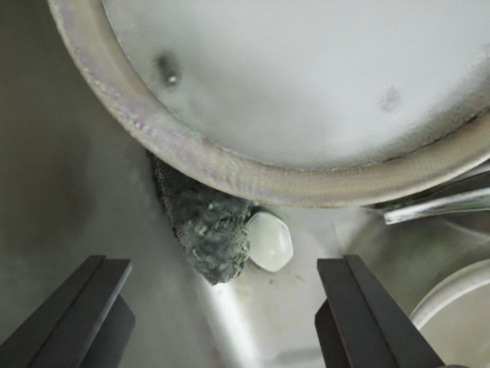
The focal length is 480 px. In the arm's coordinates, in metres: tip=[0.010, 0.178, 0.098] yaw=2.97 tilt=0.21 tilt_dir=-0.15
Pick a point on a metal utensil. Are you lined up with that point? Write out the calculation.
Metal utensil: pixel (472, 204)
Going straight down, the gripper lands at: (271, 201)
Gap right in the picture ≈ 0.085 m
Gap up in the picture ≈ 0.008 m
Picture right, in the arm's axes = (cos(yaw), sin(yaw)) = (cos(2.97), sin(2.97)) = (-0.985, 0.171)
Picture up, in the arm's axes = (-sin(yaw), cos(yaw)) = (-0.171, -0.985)
Move = gap right × picture right + gap up × picture up = 0.085 × (-0.985, 0.171) + 0.008 × (-0.171, -0.985) = (-0.085, 0.007) m
New position = tip + move = (0.010, 0.178) + (-0.085, 0.007) = (-0.075, 0.185) m
Distance to move = √((-0.085)² + 0.007²) = 0.085 m
Lined up (within 0.02 m)? 0.085 ≥ 0.02, so no
